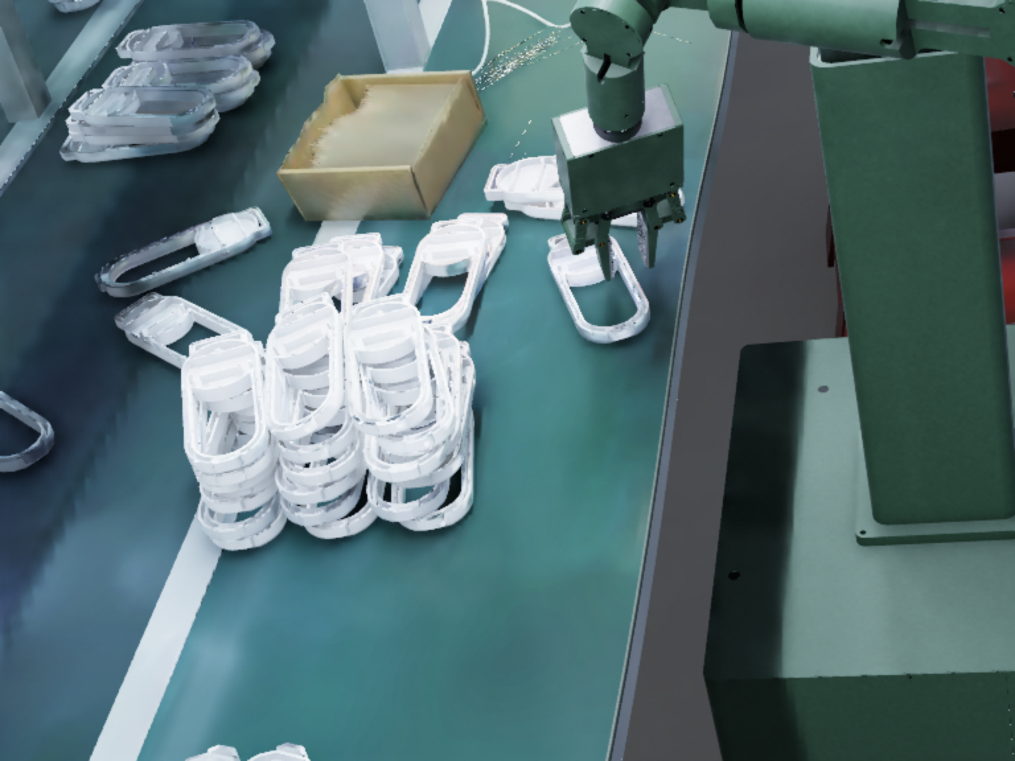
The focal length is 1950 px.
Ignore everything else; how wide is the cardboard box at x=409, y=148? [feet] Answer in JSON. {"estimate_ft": 0.6}
